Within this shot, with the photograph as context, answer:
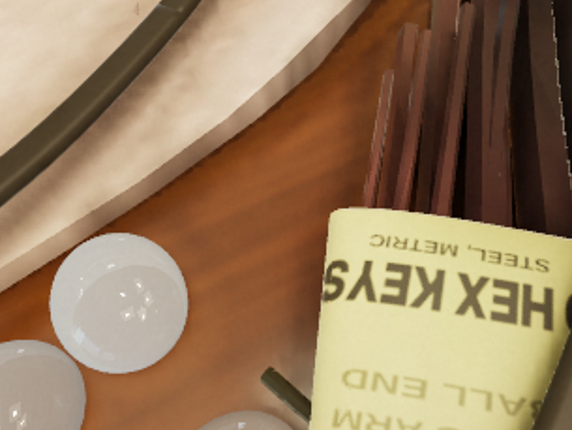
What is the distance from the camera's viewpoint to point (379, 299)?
0.193ft

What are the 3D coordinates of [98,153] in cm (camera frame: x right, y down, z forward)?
(-3.0, -1.1, 8.9)

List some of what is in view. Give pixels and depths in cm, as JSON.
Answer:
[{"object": "glossy white disc", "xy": [104, 295], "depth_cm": 7.6}]

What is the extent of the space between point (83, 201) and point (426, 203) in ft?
0.177

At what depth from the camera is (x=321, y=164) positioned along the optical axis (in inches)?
3.66

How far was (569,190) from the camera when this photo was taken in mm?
72

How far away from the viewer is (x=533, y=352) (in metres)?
0.054

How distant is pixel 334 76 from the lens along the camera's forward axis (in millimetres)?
103

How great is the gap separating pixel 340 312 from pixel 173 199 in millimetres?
42

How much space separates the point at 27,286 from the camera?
8.5 cm

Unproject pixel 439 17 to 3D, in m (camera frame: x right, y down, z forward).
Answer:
(0.032, -0.041, 0.099)

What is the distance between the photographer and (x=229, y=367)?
7.8 centimetres

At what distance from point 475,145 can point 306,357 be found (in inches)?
1.60

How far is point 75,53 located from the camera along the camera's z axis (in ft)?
0.311
